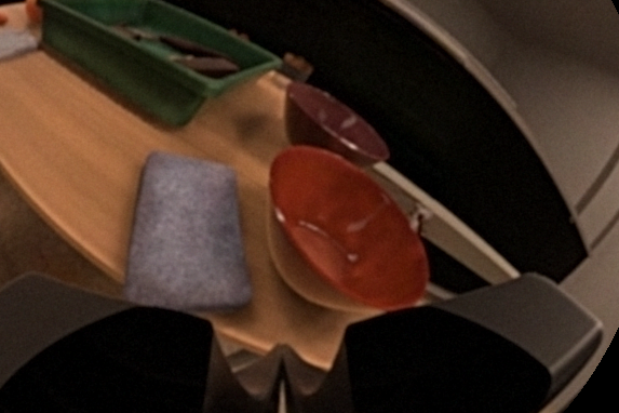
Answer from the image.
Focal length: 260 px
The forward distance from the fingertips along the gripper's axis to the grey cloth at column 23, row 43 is 13.1 cm.
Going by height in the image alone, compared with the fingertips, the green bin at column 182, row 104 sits higher.
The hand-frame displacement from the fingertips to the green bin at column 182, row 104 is 9.3 cm left, 11.6 cm up and 14.9 cm forward.
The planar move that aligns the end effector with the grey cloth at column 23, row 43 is 34.0 cm left and 22.8 cm up.
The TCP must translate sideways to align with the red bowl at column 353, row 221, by 6.7 cm right.
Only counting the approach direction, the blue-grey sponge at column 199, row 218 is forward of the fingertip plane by 6.2 cm.
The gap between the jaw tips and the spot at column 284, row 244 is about 5.4 cm.
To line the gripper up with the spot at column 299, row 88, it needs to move 2.4 cm right.
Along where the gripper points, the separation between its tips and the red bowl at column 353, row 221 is 13.5 cm.
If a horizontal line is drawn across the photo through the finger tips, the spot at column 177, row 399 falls below it.
